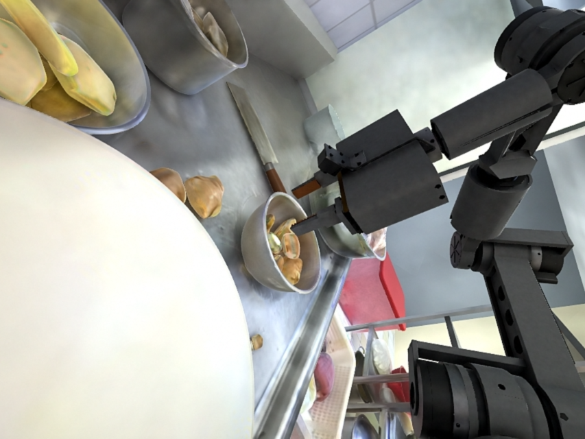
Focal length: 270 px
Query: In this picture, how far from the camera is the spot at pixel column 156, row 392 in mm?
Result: about 188 mm
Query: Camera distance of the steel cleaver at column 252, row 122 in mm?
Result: about 618 mm
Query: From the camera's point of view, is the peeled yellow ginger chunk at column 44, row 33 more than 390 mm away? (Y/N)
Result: N
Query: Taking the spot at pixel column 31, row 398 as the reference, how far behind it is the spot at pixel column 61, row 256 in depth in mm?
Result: about 29 mm
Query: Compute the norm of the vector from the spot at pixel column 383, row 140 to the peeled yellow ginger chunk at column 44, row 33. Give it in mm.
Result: about 312 mm
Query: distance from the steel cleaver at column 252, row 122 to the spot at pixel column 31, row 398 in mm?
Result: about 577 mm
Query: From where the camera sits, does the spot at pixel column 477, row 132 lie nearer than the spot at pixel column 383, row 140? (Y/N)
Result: Y
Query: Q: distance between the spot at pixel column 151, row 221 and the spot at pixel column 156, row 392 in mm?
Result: about 128 mm
